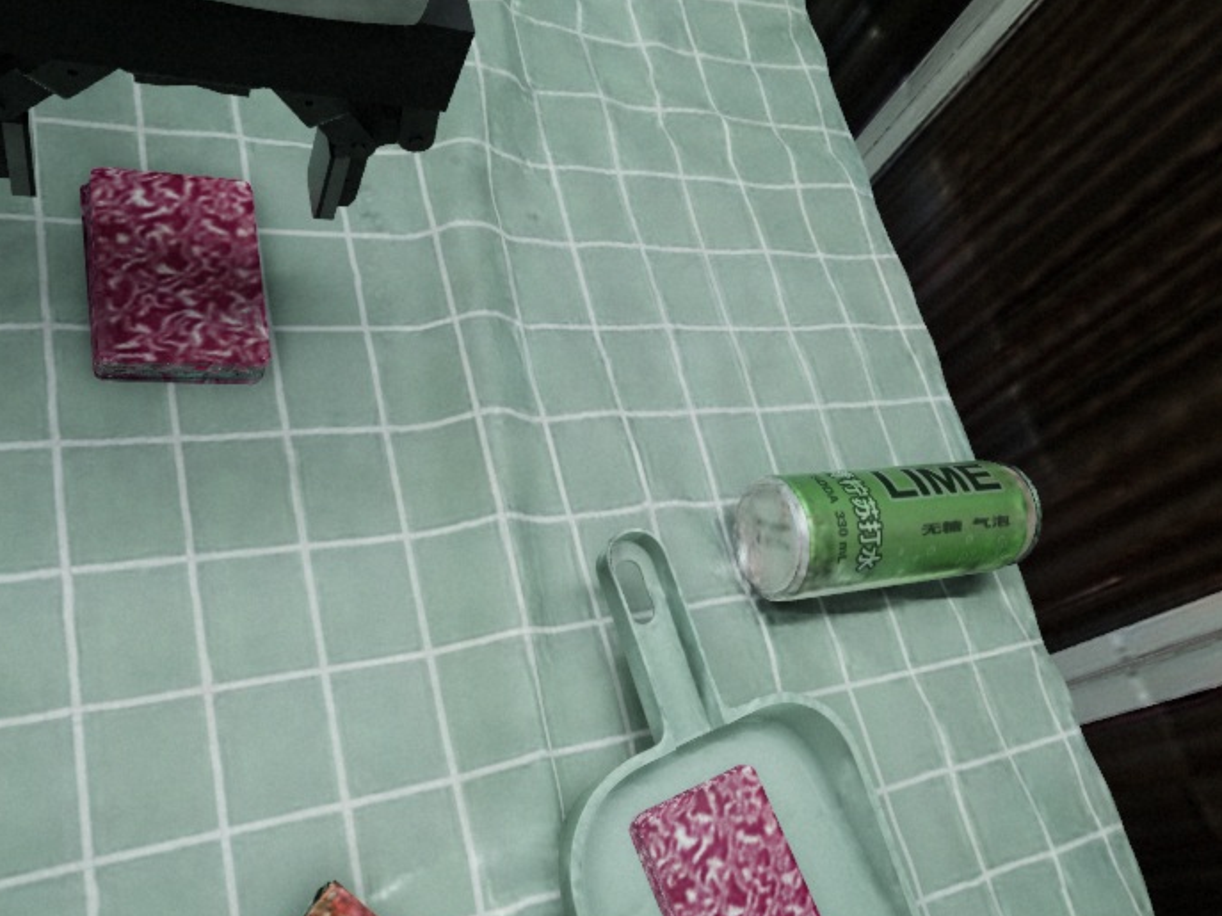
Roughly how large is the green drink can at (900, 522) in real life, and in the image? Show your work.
Real size ≈ 15.2 cm
Opposite edges: (734, 543), (1040, 505)
Size in pixels = √((1040 - 734)² + (543 - 505)²) = 308 px
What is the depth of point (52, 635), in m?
0.332
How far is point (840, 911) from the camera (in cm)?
41.1
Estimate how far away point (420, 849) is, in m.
0.355
